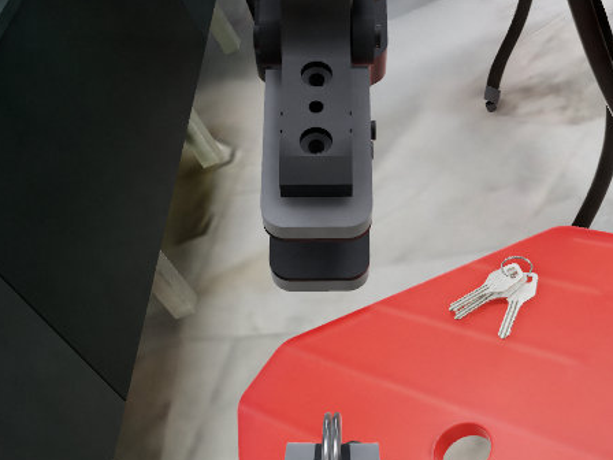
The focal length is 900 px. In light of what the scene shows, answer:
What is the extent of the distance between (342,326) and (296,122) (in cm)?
43.6

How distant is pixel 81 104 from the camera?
1115 mm

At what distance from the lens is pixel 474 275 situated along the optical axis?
58.1 cm

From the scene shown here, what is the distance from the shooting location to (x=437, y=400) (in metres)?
0.52

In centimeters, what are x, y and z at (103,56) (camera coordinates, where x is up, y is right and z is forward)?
(23.0, -26.9, 120.7)

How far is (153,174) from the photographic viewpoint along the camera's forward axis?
1.23 metres

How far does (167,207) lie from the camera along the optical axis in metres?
1.24

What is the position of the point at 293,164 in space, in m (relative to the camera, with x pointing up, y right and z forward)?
(0.012, -0.002, 0.173)

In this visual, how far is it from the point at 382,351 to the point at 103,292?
53.1 cm

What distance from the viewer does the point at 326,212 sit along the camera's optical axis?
0.17 metres

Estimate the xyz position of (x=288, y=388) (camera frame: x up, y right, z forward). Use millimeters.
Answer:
(-102, -12, 587)

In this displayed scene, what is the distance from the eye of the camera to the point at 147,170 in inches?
47.86

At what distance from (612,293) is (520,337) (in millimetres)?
59

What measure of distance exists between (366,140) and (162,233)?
1034 millimetres

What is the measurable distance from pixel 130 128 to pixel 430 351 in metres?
0.76

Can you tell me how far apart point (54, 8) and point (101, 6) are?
0.13 meters

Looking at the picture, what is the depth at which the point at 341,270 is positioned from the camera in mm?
195

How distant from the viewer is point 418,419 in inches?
20.52
